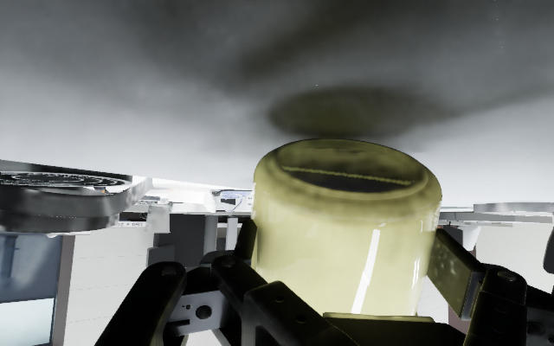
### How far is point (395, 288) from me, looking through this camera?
Estimated at 13.1 cm.

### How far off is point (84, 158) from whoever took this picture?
About 29.3 cm.

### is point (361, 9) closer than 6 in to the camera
Yes.

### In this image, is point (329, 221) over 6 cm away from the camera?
Yes.

